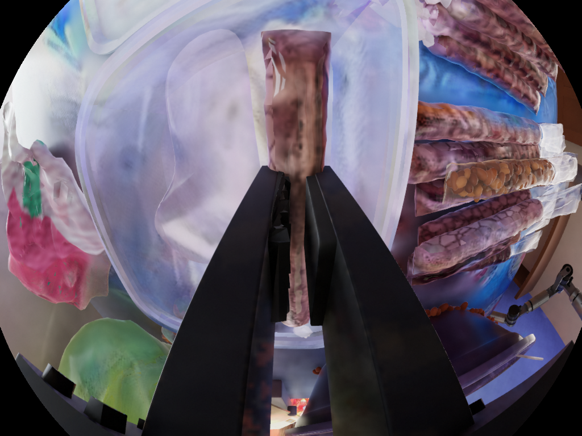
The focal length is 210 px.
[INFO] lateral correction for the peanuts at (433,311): right
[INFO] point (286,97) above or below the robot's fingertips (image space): above
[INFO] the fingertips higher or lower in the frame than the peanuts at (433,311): higher
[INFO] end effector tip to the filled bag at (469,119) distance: 10 cm
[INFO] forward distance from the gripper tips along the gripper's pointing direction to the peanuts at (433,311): 3 cm
